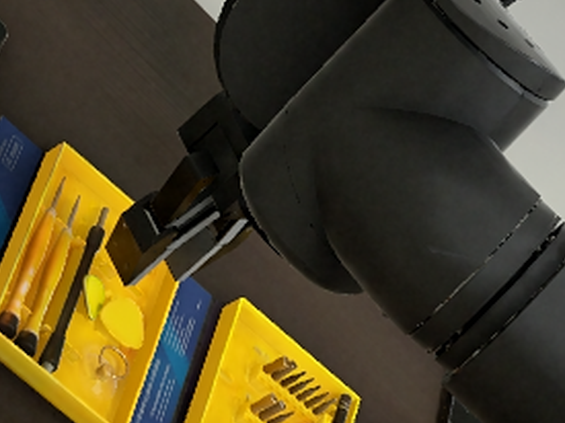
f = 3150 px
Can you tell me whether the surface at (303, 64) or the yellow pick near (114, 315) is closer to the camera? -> the surface at (303, 64)
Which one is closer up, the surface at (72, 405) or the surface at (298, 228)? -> the surface at (298, 228)
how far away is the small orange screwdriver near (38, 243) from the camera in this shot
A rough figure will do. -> approx. 1.7 metres
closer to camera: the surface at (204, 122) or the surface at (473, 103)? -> the surface at (473, 103)
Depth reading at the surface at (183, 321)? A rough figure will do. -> approx. 1.8 metres
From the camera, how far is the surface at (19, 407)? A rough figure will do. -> approx. 1.7 metres
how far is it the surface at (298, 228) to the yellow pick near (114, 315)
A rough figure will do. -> approx. 0.5 metres
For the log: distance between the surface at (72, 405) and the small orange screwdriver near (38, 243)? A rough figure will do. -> approx. 0.1 metres
